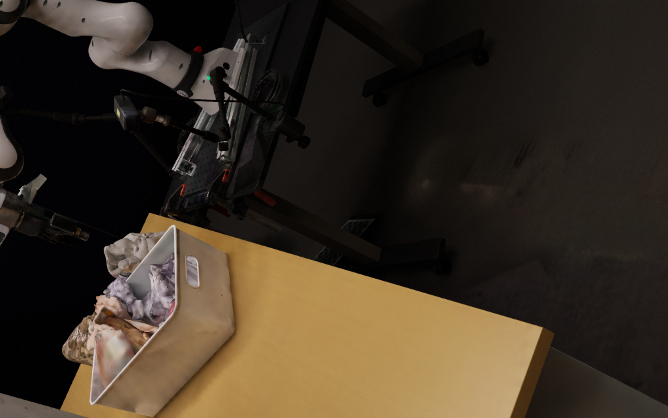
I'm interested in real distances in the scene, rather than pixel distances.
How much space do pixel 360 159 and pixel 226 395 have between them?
1.58 m

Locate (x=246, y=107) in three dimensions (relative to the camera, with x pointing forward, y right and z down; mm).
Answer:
(2157, -251, -293)

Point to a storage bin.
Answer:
[162, 368]

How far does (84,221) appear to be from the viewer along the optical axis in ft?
12.18

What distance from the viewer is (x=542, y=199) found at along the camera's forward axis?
7.092 ft

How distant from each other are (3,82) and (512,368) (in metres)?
3.11

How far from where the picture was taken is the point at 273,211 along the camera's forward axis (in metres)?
2.27

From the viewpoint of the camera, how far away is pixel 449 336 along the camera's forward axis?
115.7 cm

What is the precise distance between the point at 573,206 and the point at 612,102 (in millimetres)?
317

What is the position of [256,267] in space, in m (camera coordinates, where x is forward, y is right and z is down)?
(1.739, -0.181, 0.136)

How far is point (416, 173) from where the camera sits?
269.2cm

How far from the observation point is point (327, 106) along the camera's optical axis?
3.44m

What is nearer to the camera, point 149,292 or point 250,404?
point 250,404

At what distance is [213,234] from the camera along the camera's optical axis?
6.557ft

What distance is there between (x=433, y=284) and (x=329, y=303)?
98.9 cm

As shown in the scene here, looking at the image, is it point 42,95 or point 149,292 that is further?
point 42,95

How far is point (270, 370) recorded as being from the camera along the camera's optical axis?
1.51 meters
